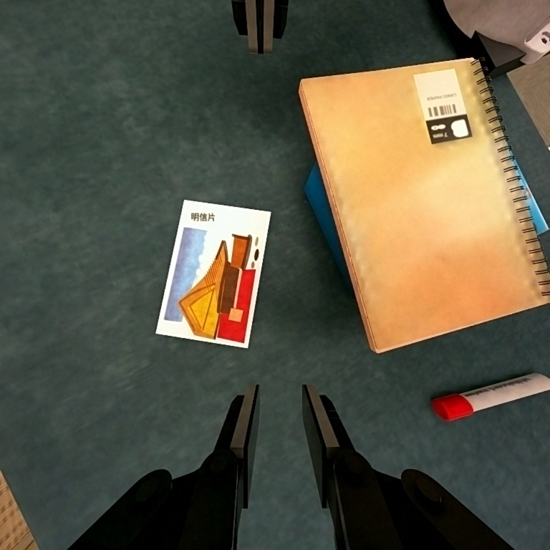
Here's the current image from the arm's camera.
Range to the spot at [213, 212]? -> Around 17.2 cm
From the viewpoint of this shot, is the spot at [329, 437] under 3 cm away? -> No
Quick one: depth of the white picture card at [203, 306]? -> Around 16.6 cm
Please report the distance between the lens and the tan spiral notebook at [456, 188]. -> Around 12.5 cm
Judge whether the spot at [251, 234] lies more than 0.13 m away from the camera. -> Yes
